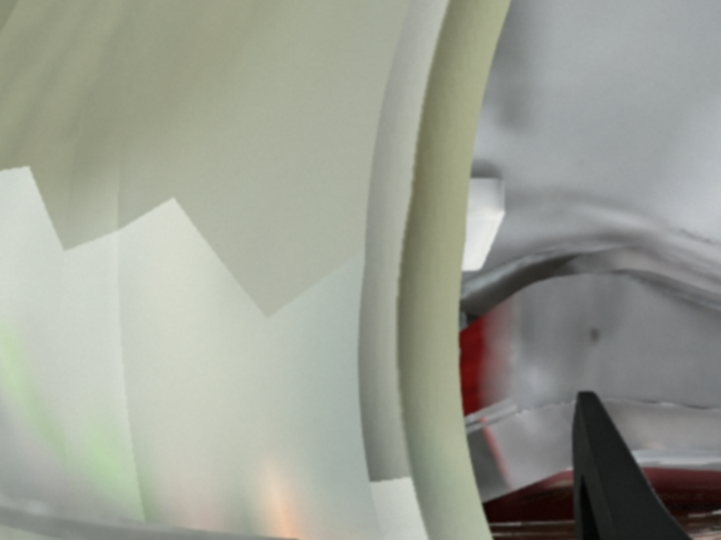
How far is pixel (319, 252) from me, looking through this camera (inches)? About 0.8 in.
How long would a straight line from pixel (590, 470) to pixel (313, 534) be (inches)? About 3.0 in.
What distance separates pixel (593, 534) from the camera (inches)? About 3.4 in.
